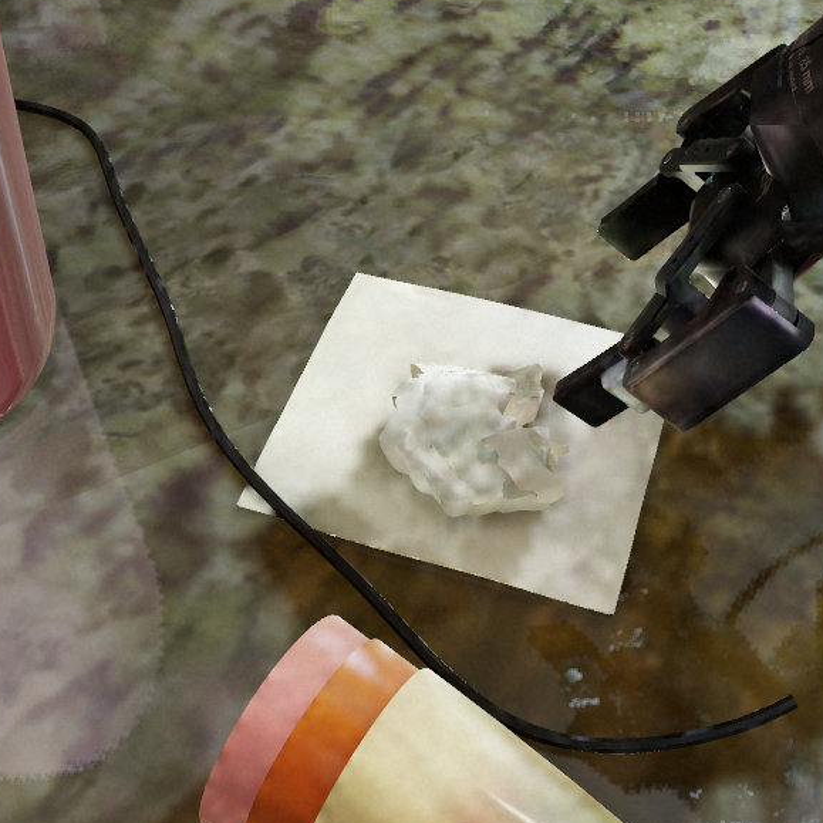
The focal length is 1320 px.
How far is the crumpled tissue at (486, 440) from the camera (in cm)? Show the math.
Physical span ≈ 7.0 cm
Endpoints: (379, 439), (552, 441)
Apparent span = √((552 − 379)² + (441 − 439)²) = 173 px
Distance from the camera = focal length × physical span ÷ apparent span = 1320 × 7.0 ÷ 173 = 53.4 cm
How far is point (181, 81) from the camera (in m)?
0.73
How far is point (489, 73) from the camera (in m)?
0.75
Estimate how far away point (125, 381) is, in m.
0.58
